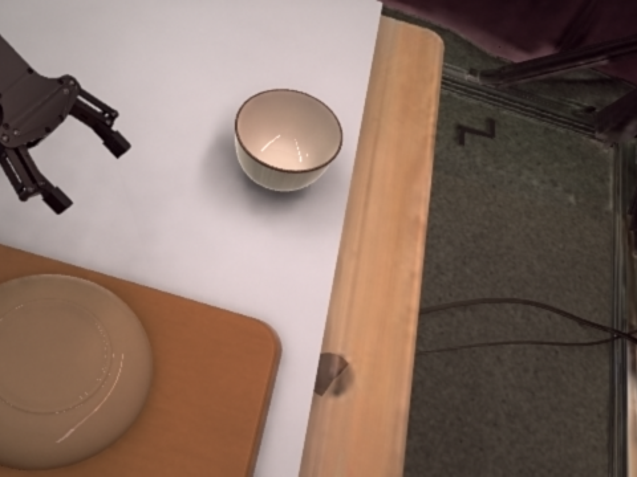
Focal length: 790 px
How much farther from the viewer is the bowl at (283,143) than pixel (153,440), in centimeters? A rough figure will do. Number only.
22
How much farther from the viewer is pixel (210,154) than pixel (231,342), in centimeters? A rough figure will do. Number only.
13
How much farther from the viewer is pixel (437,382) than pixel (284,45), in centimeters? A rough figure will do. Number only.
55
How much farther from the viewer is pixel (198,175) than the beige plate at (84,374), in centimeters? A rough figure will do. Number only.
19
What's the camera depth reading for pixel (11,289), in centimeters? A rough figure will do. Number only.
68
